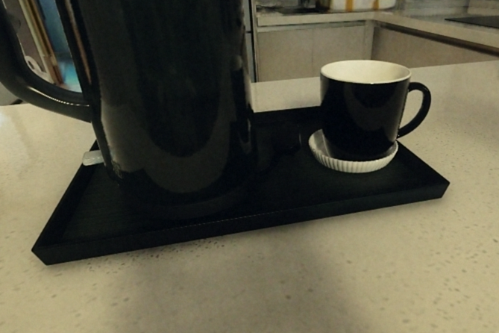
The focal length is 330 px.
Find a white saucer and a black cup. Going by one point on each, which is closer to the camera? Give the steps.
White saucer: at (321, 151), depth ≈ 39.8 cm
Black cup: at (369, 88), depth ≈ 30.5 cm
Comparison: 30.5 < 39.8
Closer to the camera: black cup
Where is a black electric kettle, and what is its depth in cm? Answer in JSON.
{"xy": [176, 22], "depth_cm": 22.2}
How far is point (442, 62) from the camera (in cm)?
144.7
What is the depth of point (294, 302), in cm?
22.6
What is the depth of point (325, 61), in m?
1.97
